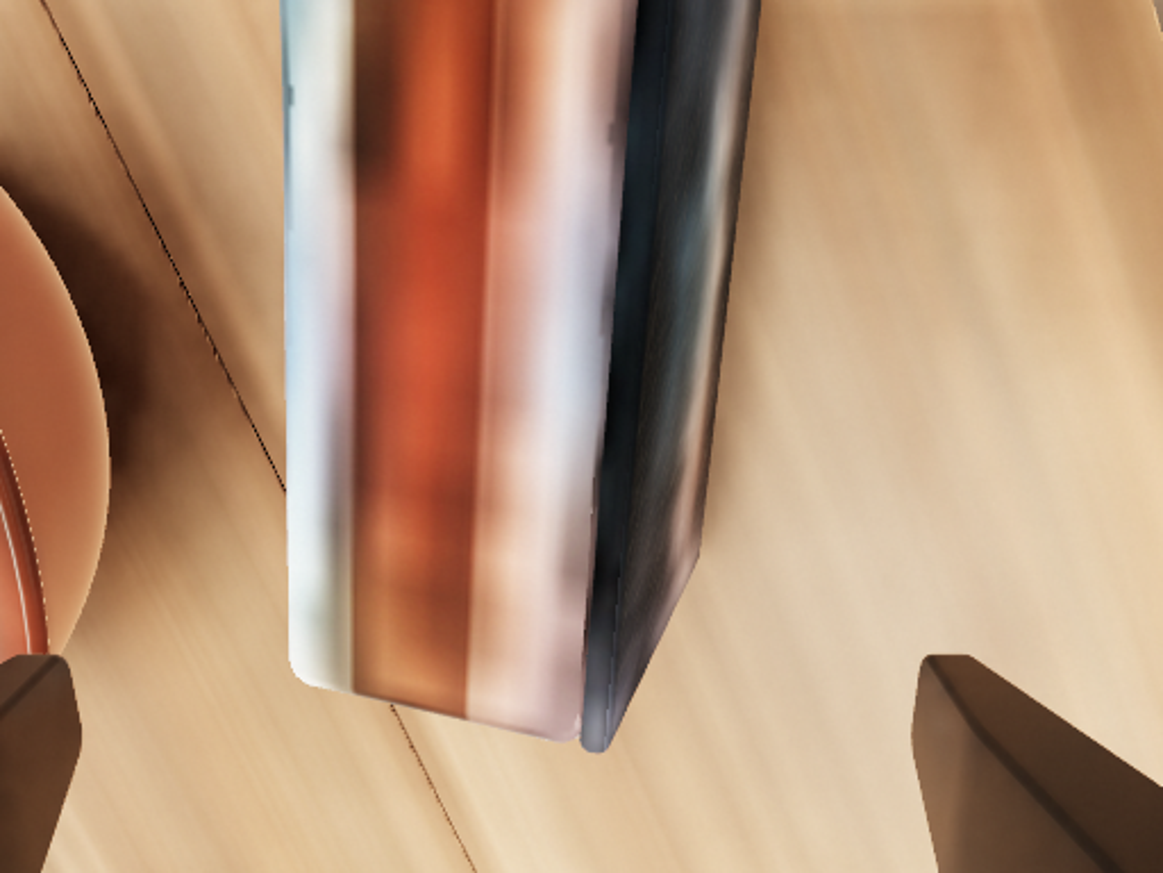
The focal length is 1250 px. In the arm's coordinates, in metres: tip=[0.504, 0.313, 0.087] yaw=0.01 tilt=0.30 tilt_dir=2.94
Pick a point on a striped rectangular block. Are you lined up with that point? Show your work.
Striped rectangular block: at (548, 146)
Going straight down, the gripper lands at: (566, 597)
Gap right in the picture ~ -0.002 m
Gap up in the picture ~ 0.047 m
Picture right, in the arm's axes = (cos(yaw), sin(yaw)) = (cos(0.01), sin(0.01)) = (1.000, 0.010)
Picture up, in the arm's axes = (-sin(yaw), cos(yaw)) = (-0.010, 1.000)
Move = gap right * picture right + gap up * picture up = -0.002 * (1.000, 0.010) + 0.047 * (-0.010, 1.000) = (-0.002, 0.047) m
Target = tip + move = (0.504, 0.313) + (-0.002, 0.047) = (0.502, 0.360) m
Distance to move = sqrt((-0.002)**2 + 0.047**2) = 0.047 m
Lined up (within 0.02 m)? 0.047 >= 0.02, so no
